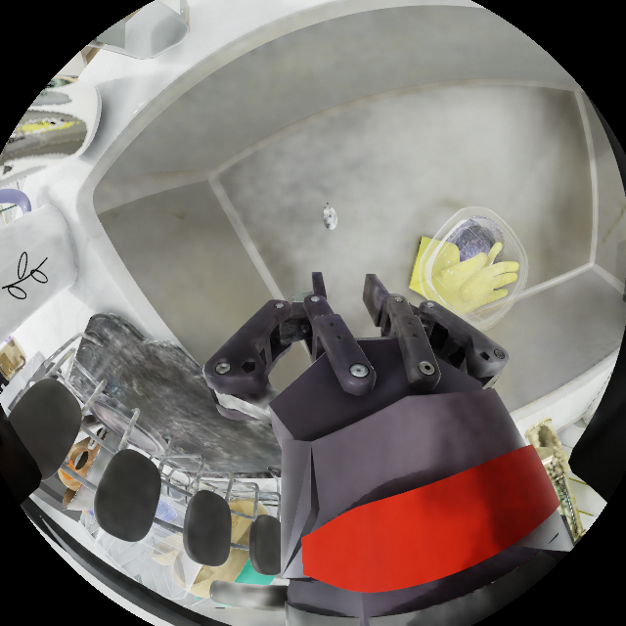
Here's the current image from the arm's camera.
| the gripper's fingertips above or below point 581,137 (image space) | below |
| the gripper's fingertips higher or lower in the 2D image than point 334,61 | lower |
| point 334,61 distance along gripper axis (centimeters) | 4.2 |
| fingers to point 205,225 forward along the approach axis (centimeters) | 13.9 |
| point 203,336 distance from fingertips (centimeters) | 14.7 |
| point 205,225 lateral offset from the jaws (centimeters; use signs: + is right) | -14.7 |
